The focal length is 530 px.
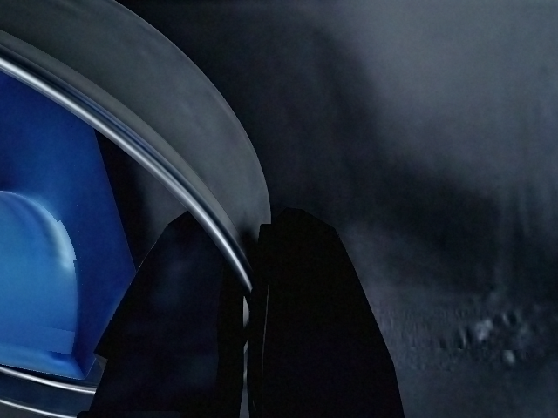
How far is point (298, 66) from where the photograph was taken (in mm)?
99

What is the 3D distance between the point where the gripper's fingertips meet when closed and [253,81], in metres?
0.033

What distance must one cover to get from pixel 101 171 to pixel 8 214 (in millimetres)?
18

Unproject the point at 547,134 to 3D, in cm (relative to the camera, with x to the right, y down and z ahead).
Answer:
(4.9, -1.4, 9.7)

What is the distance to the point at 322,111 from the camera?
4.12 inches

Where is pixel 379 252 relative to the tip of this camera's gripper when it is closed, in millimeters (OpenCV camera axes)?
(29, 4, 34)

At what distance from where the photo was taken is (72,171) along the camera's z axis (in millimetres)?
91

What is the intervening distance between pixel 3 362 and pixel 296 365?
75mm

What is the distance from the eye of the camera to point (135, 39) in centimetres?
7.3

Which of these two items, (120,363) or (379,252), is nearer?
(120,363)

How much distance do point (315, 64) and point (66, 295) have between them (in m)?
0.064

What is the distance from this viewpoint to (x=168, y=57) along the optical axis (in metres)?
0.075

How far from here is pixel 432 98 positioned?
9.8 centimetres

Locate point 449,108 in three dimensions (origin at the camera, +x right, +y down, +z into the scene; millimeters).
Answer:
(32, -19, 99)

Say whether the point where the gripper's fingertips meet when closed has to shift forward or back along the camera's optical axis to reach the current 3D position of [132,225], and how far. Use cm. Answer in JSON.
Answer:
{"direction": "forward", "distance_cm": 2.3}

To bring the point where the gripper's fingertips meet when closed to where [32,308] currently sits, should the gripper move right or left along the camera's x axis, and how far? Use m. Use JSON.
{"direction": "left", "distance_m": 0.043}

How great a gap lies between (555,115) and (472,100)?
1.4 centimetres

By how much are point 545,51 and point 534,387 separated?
0.082 meters

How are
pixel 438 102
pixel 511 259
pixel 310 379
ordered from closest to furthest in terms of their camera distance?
pixel 310 379 → pixel 438 102 → pixel 511 259

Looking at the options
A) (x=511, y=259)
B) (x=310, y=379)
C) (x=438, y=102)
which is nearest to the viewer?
(x=310, y=379)

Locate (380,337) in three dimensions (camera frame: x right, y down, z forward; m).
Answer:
(0.013, 0.016, 0.066)

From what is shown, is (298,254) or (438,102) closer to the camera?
(298,254)

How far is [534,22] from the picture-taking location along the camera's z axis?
8.5cm

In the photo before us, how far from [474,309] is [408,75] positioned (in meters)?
0.067

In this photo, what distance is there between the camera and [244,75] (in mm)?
103

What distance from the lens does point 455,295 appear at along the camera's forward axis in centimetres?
13.3

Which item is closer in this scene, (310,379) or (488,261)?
(310,379)
